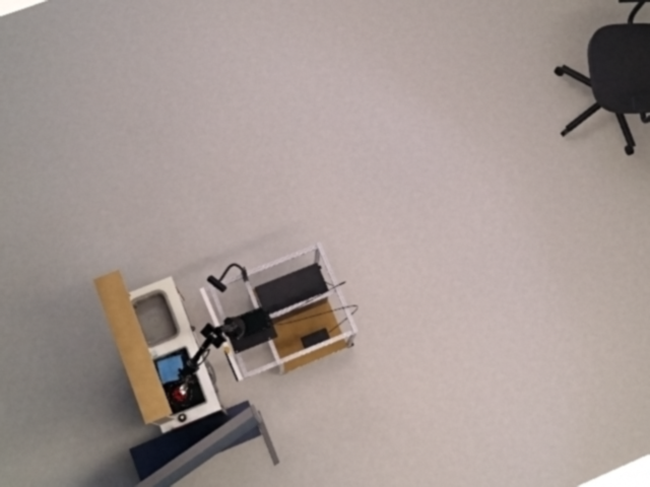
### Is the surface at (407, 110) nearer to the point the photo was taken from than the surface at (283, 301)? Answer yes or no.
No

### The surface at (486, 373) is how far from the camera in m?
4.67

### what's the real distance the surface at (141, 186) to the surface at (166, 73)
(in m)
0.67

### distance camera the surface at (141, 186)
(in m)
4.84

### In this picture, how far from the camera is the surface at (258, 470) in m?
4.51

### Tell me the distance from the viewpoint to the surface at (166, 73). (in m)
5.01

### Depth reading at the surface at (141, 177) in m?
4.86

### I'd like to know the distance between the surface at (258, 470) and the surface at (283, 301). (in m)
0.89

